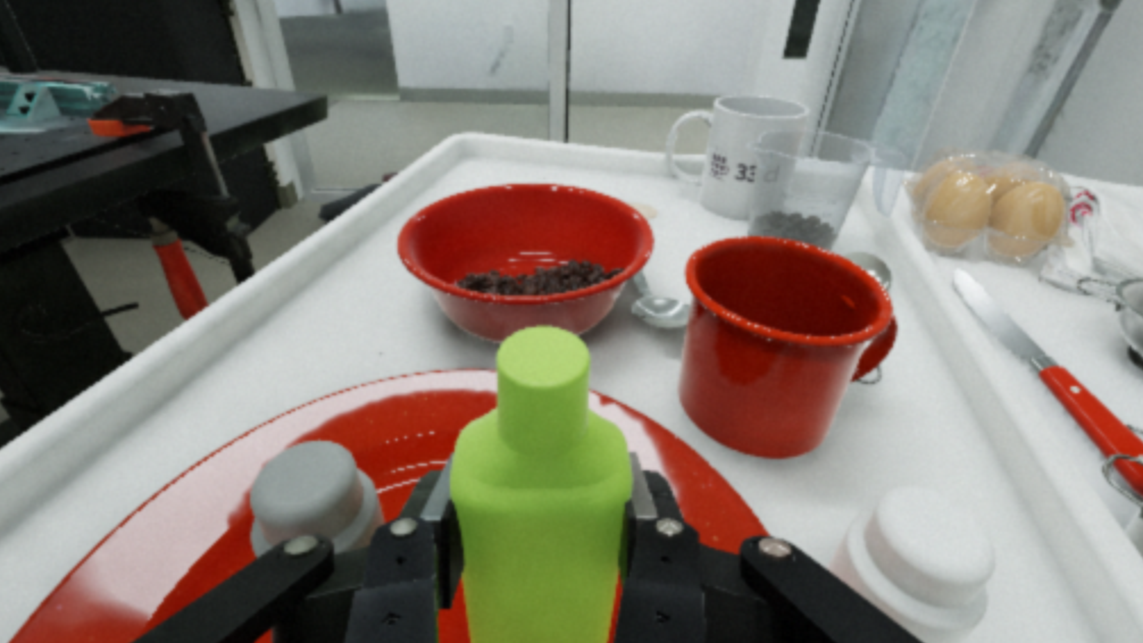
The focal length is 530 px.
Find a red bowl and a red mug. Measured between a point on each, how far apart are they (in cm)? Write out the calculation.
Red bowl: at (501, 216), depth ≈ 41.0 cm
Red mug: at (778, 351), depth ≈ 22.3 cm
Gap across the image ≈ 15.7 cm
Depth gap = 41.0 − 22.3 = 18.7 cm
Distance = √(gap across the image² + depth gap²) = √(15.7² + 18.7²) = 24.4 cm
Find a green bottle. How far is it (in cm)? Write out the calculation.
Pixel: (541, 525)
Opposite edges: (461, 533), (619, 533)
Apparent size = 619 − 461 = 158 px
True size ≈ 3.7 cm
Depth = focal length × true size ÷ apparent size = 530 × 3.7 ÷ 158 = 12.4 cm
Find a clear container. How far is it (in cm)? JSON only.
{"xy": [801, 187], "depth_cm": 39.1}
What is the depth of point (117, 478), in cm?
24.5
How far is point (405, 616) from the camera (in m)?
0.08
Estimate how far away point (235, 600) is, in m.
0.09
